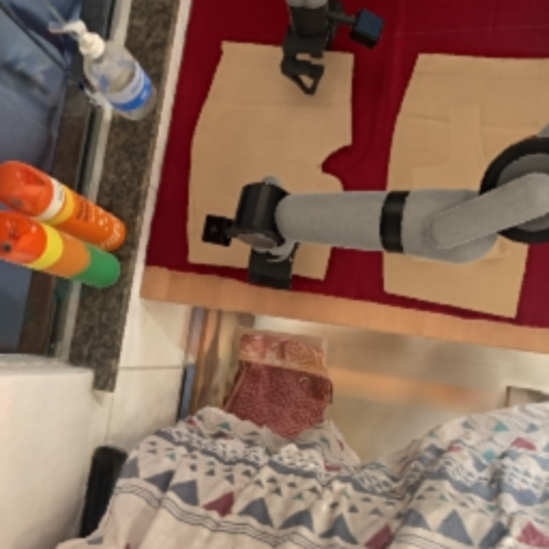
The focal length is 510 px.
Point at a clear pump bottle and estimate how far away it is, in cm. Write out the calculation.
Pixel: (101, 69)
Edge pixels: (71, 19), (147, 114)
Span in pixels = √((147 − 71)² + (114 − 19)²) = 122 px
True span ≈ 17.5 cm
Distance = focal length × true span / span in pixels = 510 × 17.5 / 122 = 73.2 cm
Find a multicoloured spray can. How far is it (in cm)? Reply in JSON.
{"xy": [71, 262], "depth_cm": 65.8}
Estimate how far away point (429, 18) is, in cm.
86.0
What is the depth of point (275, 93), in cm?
87.8
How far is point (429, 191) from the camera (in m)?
0.484
